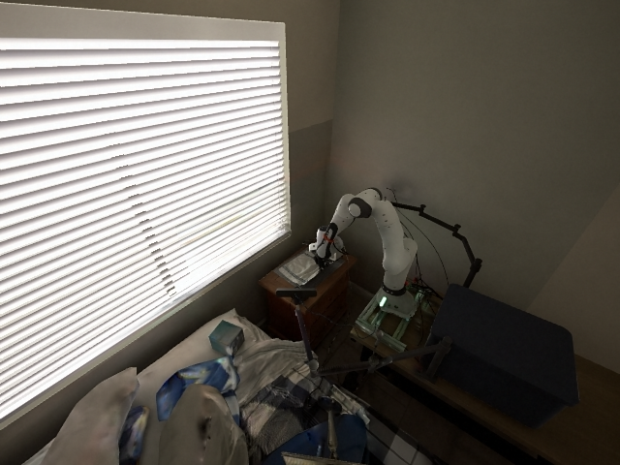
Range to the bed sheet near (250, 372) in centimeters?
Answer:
133 centimeters.
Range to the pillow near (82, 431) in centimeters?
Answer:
98 centimeters.
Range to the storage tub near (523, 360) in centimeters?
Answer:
107 centimeters.
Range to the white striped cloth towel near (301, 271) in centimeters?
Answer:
197 centimeters.
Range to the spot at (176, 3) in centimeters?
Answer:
99 centimeters.
